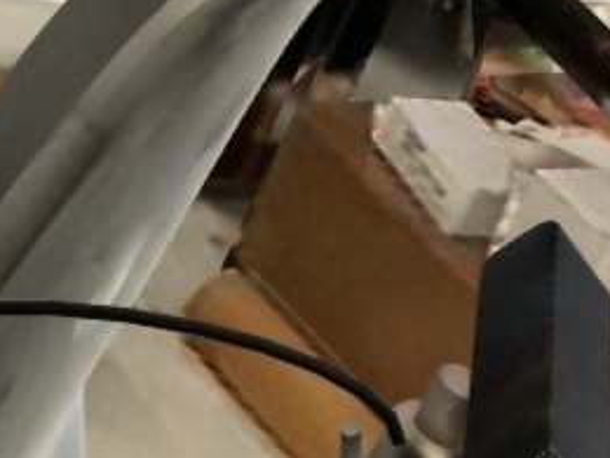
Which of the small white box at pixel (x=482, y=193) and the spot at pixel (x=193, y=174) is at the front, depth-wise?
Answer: Going with the spot at pixel (x=193, y=174).
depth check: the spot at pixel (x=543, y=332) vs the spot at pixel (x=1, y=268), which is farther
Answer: The spot at pixel (x=1, y=268), it's more distant.
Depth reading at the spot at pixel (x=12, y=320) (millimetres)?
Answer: The spot at pixel (x=12, y=320) sits about 1019 mm away.
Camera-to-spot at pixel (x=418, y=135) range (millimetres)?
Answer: 2429 mm or so.
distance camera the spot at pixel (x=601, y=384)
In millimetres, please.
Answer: Roughly 759 mm.
